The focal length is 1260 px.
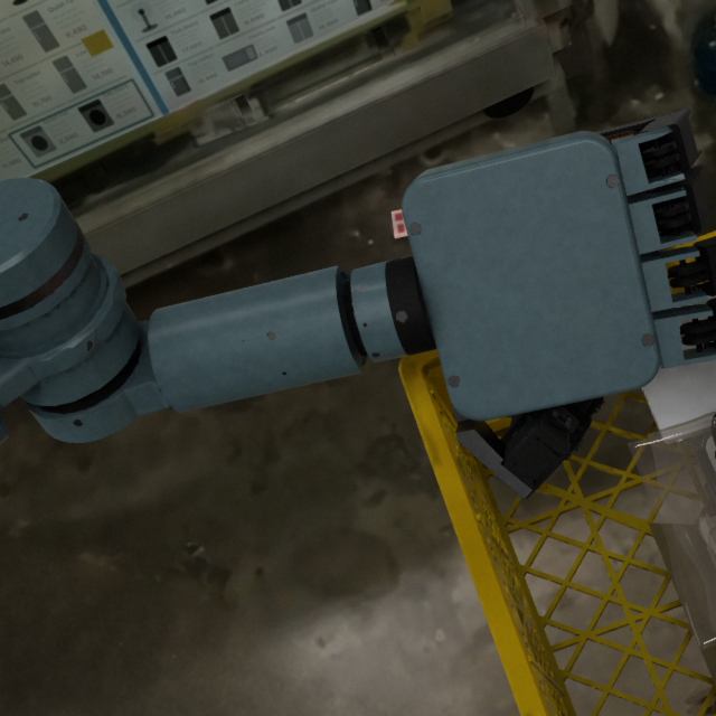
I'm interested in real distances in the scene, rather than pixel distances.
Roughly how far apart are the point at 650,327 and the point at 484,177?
92 mm

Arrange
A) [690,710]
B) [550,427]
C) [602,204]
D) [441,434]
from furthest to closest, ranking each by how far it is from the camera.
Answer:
1. [690,710]
2. [441,434]
3. [550,427]
4. [602,204]

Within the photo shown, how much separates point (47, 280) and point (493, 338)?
7.25 inches

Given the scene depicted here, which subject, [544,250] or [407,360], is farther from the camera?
[407,360]

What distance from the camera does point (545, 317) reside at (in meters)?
0.524

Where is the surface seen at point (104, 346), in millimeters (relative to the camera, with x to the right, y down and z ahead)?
(-108, -5, 538)

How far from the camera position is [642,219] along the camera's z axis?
1.672 feet

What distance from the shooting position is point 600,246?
1.684ft

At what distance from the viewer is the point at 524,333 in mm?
527

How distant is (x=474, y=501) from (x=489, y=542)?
2.3cm

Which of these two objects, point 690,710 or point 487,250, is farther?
point 690,710

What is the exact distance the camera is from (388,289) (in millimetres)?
529

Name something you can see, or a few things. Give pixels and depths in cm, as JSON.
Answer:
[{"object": "yellow plastic crate", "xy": [528, 649], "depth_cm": 60.7}]

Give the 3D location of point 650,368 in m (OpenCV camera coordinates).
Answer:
(0.121, 0.004, 0.523)

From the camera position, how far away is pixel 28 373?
1.718 ft

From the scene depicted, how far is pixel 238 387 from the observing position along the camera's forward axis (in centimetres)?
54.9

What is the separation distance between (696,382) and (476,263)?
18.2 cm

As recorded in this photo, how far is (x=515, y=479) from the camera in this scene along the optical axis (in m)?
0.538
